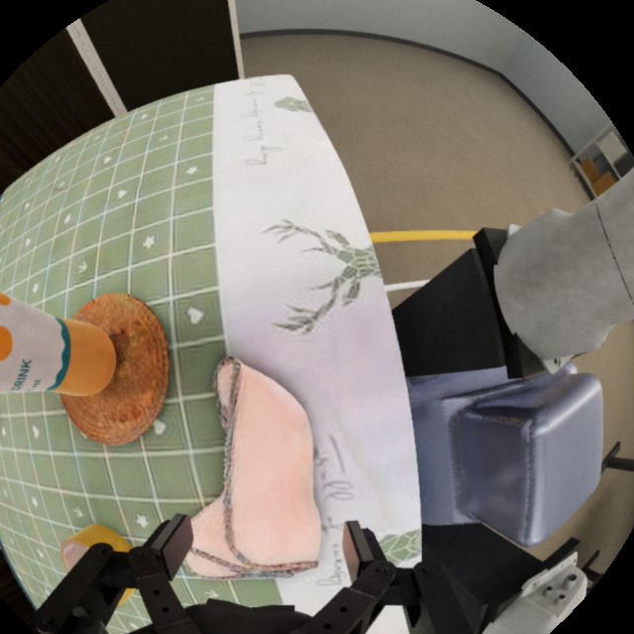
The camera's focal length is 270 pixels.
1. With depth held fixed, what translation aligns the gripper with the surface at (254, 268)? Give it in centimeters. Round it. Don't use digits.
Two centimetres left, eighteen centimetres up
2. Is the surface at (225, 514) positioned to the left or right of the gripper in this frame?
Left
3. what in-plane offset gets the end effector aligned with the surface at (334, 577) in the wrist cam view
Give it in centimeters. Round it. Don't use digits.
Six centimetres right, thirteen centimetres down
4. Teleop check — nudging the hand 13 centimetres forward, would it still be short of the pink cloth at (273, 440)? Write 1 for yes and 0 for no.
0
